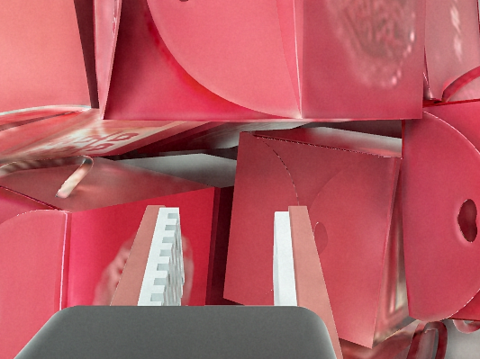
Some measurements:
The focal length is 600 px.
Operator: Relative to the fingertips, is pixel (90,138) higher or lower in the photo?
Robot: Higher.
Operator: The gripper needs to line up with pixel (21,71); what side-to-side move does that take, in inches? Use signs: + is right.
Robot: -3.1
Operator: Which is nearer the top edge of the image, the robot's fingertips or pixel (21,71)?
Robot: Pixel (21,71).
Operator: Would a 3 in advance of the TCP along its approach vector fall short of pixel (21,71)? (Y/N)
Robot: Y.
